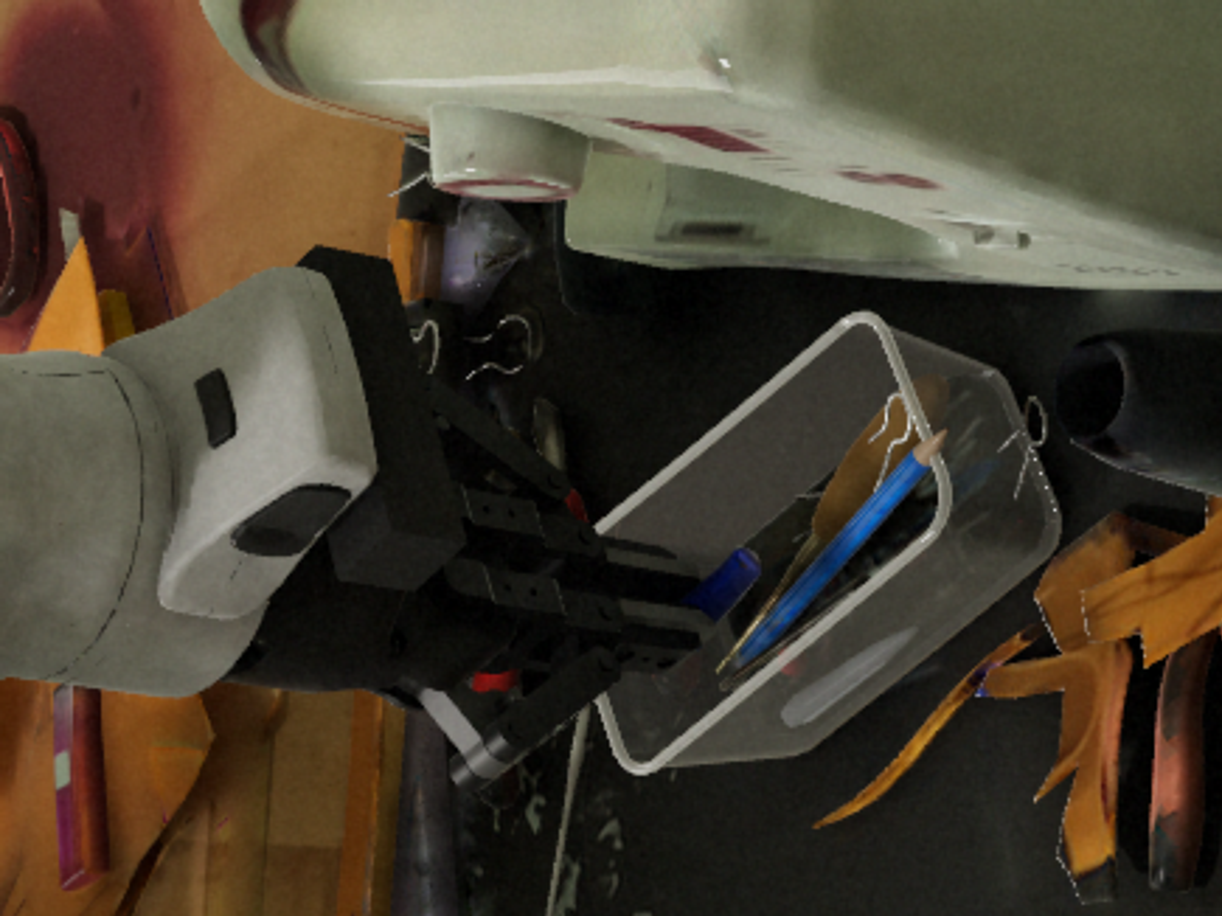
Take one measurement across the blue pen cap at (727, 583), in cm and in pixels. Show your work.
Physical size: about 2.2 cm
Endpoints: (702, 609), (755, 556)
Apparent size = sqrt((755 - 702)^2 + (609 - 556)^2) = 75 px
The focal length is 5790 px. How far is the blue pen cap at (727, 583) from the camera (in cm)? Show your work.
Distance from the camera = focal length * physical size / apparent size = 5790 * 2.2 / 75 = 169.8 cm
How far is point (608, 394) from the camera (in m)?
1.797
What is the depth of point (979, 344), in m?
1.675
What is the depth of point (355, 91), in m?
1.509
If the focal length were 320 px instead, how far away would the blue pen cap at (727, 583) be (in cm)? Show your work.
Distance from the camera = focal length * physical size / apparent size = 320 * 2.2 / 75 = 9.4 cm
